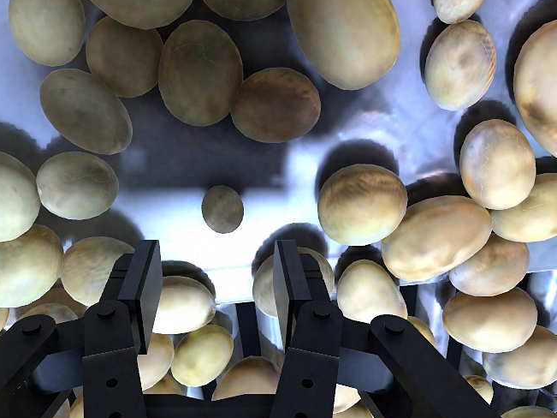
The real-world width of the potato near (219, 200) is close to 20 mm.
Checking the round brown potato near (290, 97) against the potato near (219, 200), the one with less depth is the round brown potato.
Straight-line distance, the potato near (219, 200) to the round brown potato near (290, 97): 56 mm.
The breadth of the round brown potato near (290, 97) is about 35 mm.
